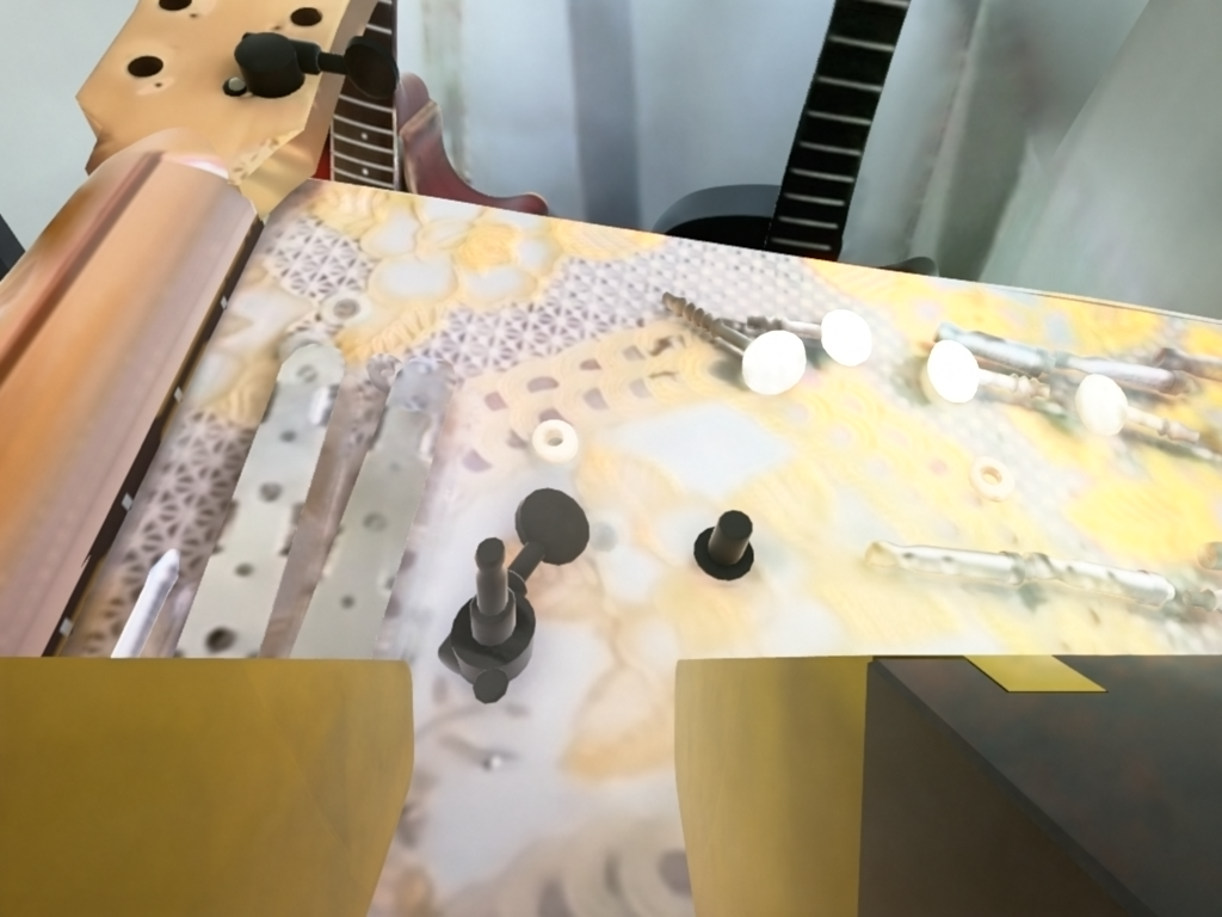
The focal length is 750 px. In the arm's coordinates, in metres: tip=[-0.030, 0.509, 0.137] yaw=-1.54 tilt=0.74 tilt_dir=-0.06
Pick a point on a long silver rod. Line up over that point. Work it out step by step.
Long silver rod: pixel (979, 561)
Going straight down, the gripper lands at: (539, 815)
Error right in the picture ≈ 0.097 m
Error up in the picture ≈ 0.053 m
Picture right, in the arm's axes = (cos(yaw), sin(yaw)) = (cos(-1.54), sin(-1.54)) = (0.031, -1.000)
Picture up, in the arm's axes = (-sin(yaw), cos(yaw)) = (1.000, 0.031)
Move = error right × picture right + error up × picture up = 0.097 × (0.031, -1.000) + 0.053 × (1.000, 0.031) = (0.056, -0.095) m
Target = tip + move = (-0.030, 0.509) + (0.056, -0.095) = (0.026, 0.414) m
Distance to move = √(0.056² + (-0.095)²) = 0.110 m
Lined up before the move (within 0.02 m)? 0.110 ≥ 0.02, so no
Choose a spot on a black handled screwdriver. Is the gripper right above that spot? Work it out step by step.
Black handled screwdriver: pixel (134, 629)
Going straight down, the gripper lands at: (539, 815)
Error right in the picture ≈ -0.077 m
Error up in the picture ≈ 0.028 m
Picture right, in the arm's axes = (cos(yaw), sin(yaw)) = (cos(-1.54), sin(-1.54)) = (0.031, -1.000)
Picture up, in the arm's axes = (-sin(yaw), cos(yaw)) = (1.000, 0.031)
Move = error right × picture right + error up × picture up = -0.077 × (0.031, -1.000) + 0.028 × (1.000, 0.031) = (0.026, 0.078) m
Target = tip + move = (-0.030, 0.509) + (0.026, 0.078) = (-0.004, 0.587) m
Distance to move = √(0.026² + 0.078²) = 0.082 m
Lined up (within 0.02 m)? 0.082 ≥ 0.02, so no
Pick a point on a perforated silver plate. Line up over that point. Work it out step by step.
Perforated silver plate: pixel (221, 610)
Going straight down, the gripper lands at: (539, 815)
Error right in the picture ≈ -0.064 m
Error up in the picture ≈ 0.033 m
Picture right, in the arm's axes = (cos(yaw), sin(yaw)) = (cos(-1.54), sin(-1.54)) = (0.031, -1.000)
Picture up, in the arm's axes = (-sin(yaw), cos(yaw)) = (1.000, 0.031)
Move = error right × picture right + error up × picture up = -0.064 × (0.031, -1.000) + 0.033 × (1.000, 0.031) = (0.031, 0.065) m
Target = tip + move = (-0.030, 0.509) + (0.031, 0.065) = (0.001, 0.574) m
Distance to move = √(0.031² + 0.065²) = 0.072 m
Lined up before the move (within 0.02 m)? 0.072 ≥ 0.02, so no
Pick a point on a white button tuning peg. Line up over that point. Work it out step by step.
White button tuning peg: pixel (784, 358)
Going straight down, the gripper lands at: (539, 815)
Error right in the picture ≈ 0.058 m
Error up in the picture ≈ 0.111 m
Picture right, in the arm's axes = (cos(yaw), sin(yaw)) = (cos(-1.54), sin(-1.54)) = (0.031, -1.000)
Picture up, in the arm's axes = (-sin(yaw), cos(yaw)) = (1.000, 0.031)
Move = error right × picture right + error up × picture up = 0.058 × (0.031, -1.000) + 0.111 × (1.000, 0.031) = (0.113, -0.055) m
Target = tip + move = (-0.030, 0.509) + (0.113, -0.055) = (0.083, 0.454) m
Distance to move = √(0.113² + (-0.055)²) = 0.126 m
Lined up before the move (within 0.02 m)? 0.126 ≥ 0.02, so no
